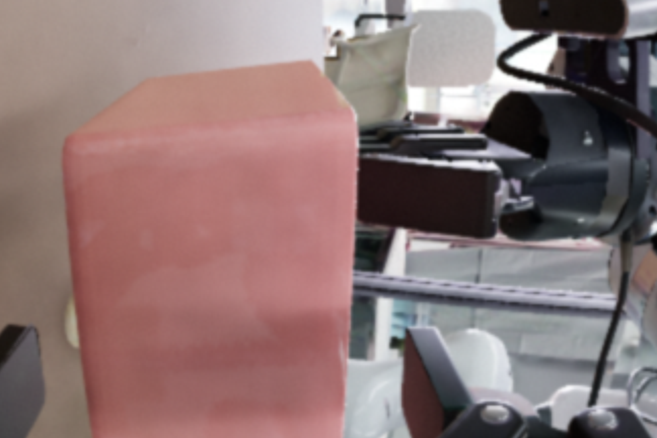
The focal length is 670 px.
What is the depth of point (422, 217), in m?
0.26
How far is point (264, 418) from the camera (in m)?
0.17
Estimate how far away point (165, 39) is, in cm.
71.8
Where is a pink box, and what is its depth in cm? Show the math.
Location: (230, 211)
Edge pixels: (69, 260), (352, 271)
Size in the image = sqrt((352 - 69)^2 + (271 - 260)^2) = 283 px
Actual size ≈ 7.0 cm
Depth = focal length * actual size / size in the image = 670 * 7.0 / 283 = 16.6 cm
